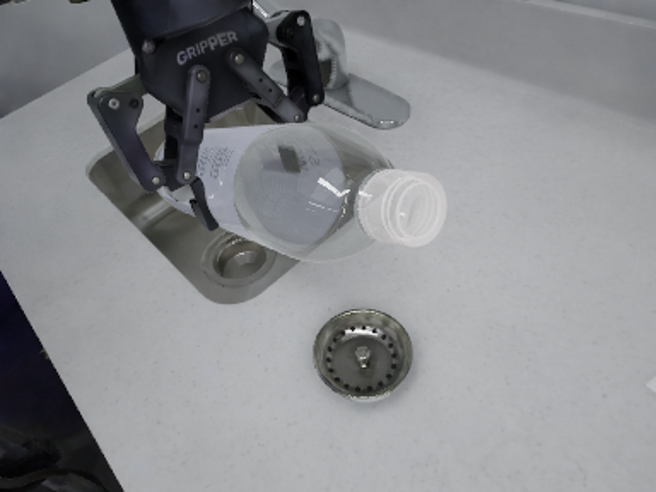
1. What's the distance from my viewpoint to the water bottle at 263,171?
9.0 inches
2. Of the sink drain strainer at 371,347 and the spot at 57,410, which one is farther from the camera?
the spot at 57,410
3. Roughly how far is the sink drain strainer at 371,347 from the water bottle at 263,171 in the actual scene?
9.1 inches
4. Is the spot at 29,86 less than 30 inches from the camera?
nope
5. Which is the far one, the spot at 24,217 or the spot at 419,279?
the spot at 24,217
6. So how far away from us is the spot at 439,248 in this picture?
18.8 inches
